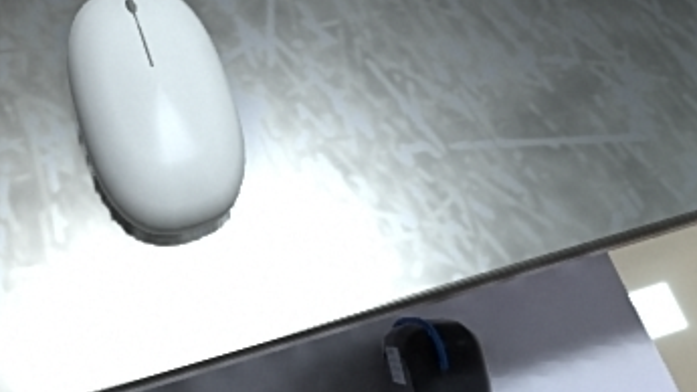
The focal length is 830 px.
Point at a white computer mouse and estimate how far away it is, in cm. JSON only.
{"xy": [130, 87], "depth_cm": 29.8}
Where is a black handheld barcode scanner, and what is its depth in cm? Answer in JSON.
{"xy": [449, 386], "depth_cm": 46.0}
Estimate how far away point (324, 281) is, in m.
0.306
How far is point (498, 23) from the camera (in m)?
0.370
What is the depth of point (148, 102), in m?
0.295
